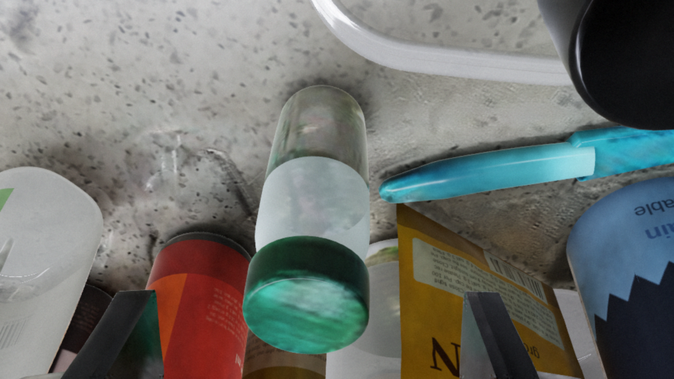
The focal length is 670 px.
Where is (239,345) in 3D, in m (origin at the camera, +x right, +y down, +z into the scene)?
(-0.046, 0.074, 0.315)

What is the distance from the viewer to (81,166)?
0.33 meters

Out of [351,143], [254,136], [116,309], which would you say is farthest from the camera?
[254,136]

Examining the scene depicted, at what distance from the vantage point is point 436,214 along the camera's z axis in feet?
1.11

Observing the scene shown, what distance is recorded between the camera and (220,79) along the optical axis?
29.1 centimetres

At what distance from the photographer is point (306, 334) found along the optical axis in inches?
8.70

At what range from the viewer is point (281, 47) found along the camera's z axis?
28.0cm

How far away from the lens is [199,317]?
12.05 inches

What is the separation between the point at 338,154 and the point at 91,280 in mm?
203

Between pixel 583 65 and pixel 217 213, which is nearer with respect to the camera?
pixel 583 65

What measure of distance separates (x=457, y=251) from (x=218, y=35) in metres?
0.15

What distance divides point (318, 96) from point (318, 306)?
0.332 ft

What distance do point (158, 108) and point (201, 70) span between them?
3.0 cm

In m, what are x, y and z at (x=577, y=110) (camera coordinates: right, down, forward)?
(0.107, -0.035, 0.296)

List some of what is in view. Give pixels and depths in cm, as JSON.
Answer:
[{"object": "blue rod", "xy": [432, 186], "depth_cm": 31.0}]

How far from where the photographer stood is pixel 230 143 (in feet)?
1.03

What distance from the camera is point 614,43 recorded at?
0.314 ft

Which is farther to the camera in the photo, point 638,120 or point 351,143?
point 351,143
